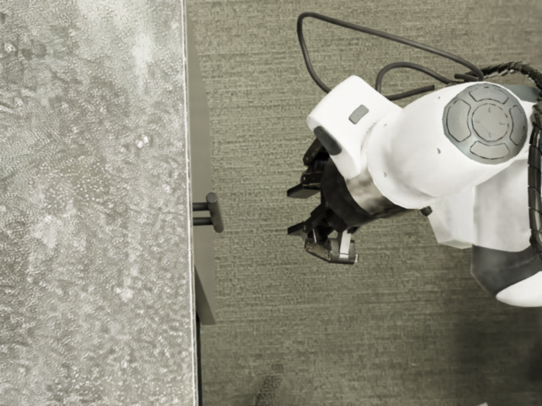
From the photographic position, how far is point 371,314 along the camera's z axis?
237.1 cm

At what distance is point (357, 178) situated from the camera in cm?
143.3

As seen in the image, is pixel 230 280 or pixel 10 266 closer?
pixel 10 266

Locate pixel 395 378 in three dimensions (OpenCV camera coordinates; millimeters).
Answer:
(180, 253, 2350)

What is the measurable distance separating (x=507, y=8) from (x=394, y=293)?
1.545 feet

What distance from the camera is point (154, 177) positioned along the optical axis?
1531mm

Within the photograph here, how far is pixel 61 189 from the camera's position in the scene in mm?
1530

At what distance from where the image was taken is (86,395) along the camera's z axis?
1.488 m

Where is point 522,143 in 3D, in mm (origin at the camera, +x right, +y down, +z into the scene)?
(204, -48, 1325)

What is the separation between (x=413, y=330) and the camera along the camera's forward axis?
2365 mm

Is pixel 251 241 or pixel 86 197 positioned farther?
pixel 251 241

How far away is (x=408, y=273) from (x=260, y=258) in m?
0.217

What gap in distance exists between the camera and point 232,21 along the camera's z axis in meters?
2.471

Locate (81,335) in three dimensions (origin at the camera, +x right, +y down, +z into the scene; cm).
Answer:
(-17.4, 12.2, 150.0)

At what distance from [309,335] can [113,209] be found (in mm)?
885

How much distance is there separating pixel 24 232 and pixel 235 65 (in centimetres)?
97.9

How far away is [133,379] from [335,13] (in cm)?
110.1

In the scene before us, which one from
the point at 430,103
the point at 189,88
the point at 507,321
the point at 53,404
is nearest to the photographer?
the point at 430,103

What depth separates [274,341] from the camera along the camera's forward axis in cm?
236.5

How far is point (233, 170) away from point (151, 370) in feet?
3.125

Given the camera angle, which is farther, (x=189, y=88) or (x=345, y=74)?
(x=345, y=74)

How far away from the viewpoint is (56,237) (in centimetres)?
152.0

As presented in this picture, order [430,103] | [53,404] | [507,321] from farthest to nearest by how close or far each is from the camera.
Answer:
[507,321] > [53,404] > [430,103]
